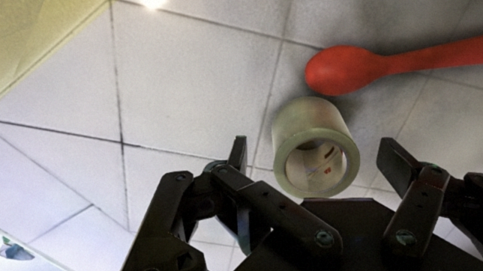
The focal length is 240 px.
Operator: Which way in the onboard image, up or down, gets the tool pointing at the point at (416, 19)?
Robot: Up.
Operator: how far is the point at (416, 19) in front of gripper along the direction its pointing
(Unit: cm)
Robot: Approx. 1.2 centimetres.
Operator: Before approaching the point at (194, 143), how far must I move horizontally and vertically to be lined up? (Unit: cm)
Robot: 9.1 centimetres left / 1.3 centimetres down.
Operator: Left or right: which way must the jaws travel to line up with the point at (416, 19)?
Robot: Right.
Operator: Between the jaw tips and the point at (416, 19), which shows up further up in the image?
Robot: The point at (416, 19).
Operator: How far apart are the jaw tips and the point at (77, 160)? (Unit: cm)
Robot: Approx. 19.7 centimetres.
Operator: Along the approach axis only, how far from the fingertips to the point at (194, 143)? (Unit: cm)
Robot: Approx. 2.3 centimetres.
